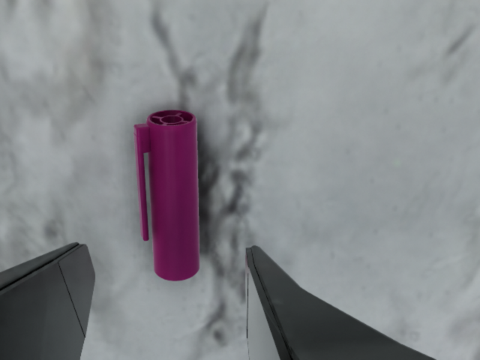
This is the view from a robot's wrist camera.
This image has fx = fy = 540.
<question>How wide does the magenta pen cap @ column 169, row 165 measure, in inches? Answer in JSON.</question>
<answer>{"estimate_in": 0.6}</answer>
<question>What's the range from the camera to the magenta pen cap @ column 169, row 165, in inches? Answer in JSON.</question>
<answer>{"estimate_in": 5.2}</answer>
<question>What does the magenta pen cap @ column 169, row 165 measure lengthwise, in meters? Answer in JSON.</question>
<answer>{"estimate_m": 0.046}</answer>
